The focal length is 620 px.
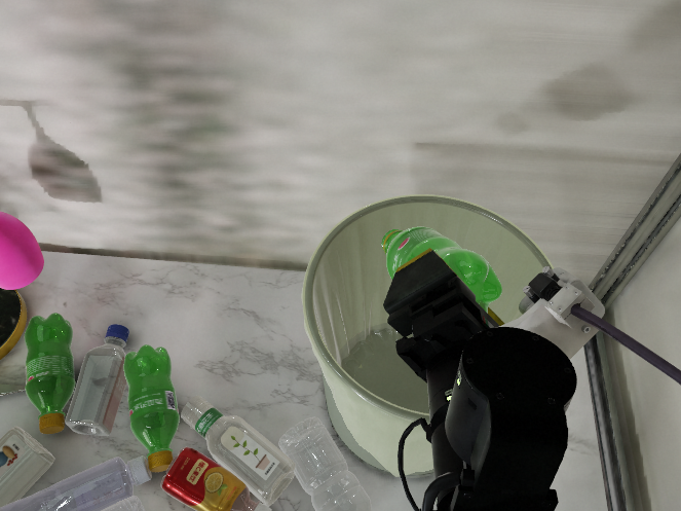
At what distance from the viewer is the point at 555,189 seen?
0.798m

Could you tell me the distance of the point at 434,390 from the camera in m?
0.417

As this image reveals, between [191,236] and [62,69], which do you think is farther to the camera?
[191,236]

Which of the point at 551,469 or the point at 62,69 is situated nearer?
the point at 551,469

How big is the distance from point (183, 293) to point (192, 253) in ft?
0.234

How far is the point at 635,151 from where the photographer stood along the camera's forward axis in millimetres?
732

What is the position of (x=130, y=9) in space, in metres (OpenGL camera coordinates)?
(-0.210, 0.246, -0.613)

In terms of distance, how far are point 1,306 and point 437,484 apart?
0.804 m

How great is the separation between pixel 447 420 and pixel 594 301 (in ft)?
0.481

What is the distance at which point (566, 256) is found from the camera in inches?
36.23

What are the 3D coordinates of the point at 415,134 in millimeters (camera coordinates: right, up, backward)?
(88, 143, -732)

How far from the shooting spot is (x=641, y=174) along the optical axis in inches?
30.04

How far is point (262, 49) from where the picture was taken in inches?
25.36

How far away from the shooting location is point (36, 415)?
84.2cm

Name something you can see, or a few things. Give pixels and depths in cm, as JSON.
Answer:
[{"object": "green plastic bottle", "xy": [144, 368], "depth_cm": 81.9}, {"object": "clear plastic bottle", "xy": [0, 465], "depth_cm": 74.8}]

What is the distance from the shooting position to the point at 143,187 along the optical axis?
0.854m

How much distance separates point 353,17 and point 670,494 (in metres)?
0.672

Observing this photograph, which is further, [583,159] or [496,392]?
[583,159]
